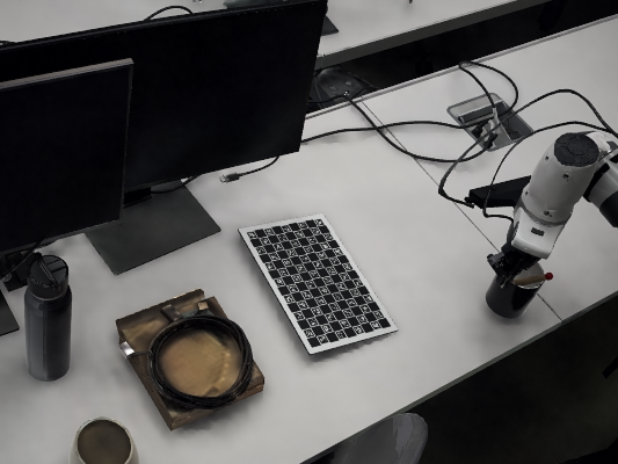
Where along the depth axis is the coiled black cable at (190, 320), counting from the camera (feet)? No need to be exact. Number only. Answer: 5
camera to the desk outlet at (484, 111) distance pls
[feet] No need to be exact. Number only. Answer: 7
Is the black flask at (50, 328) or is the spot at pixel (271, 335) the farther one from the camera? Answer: spot at pixel (271, 335)
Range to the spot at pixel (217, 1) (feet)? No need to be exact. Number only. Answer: 7
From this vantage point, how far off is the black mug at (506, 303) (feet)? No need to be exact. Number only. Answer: 6
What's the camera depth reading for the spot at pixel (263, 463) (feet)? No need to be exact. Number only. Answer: 5
